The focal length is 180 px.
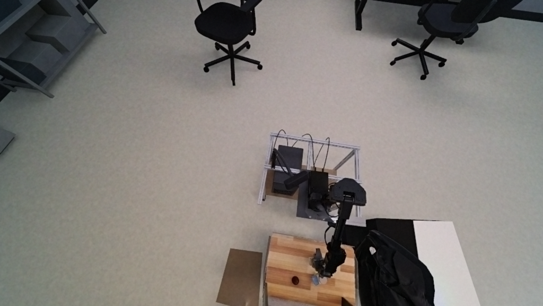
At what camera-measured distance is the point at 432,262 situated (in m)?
0.894

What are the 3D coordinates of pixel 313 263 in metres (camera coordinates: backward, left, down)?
(-0.696, -0.158, 0.418)

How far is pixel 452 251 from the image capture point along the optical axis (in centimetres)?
91.8

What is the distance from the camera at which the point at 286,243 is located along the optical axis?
0.874 m

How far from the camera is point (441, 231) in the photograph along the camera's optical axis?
95.4 cm

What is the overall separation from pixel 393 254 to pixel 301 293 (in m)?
0.464

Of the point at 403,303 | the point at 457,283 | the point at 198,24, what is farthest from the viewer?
the point at 198,24

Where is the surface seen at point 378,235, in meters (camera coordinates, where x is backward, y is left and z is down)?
(-0.910, -0.531, 0.407)

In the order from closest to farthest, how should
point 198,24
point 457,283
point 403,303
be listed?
point 403,303, point 457,283, point 198,24

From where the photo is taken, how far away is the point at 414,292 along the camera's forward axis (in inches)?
31.59

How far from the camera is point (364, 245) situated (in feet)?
3.357

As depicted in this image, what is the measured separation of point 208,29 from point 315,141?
1389 mm

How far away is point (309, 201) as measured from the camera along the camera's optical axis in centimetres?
89.4

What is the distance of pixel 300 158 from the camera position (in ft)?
3.733

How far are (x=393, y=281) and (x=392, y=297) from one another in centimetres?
6.7

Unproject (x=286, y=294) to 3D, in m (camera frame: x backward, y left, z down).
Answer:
(-0.794, -0.063, 0.610)

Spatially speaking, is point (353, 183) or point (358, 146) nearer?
point (353, 183)

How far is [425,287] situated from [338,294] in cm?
41.1

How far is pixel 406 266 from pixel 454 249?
316 millimetres

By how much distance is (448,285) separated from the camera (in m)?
0.857

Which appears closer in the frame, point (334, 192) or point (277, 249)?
point (334, 192)

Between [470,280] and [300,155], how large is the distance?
3.288ft

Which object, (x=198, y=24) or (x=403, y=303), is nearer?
(x=403, y=303)
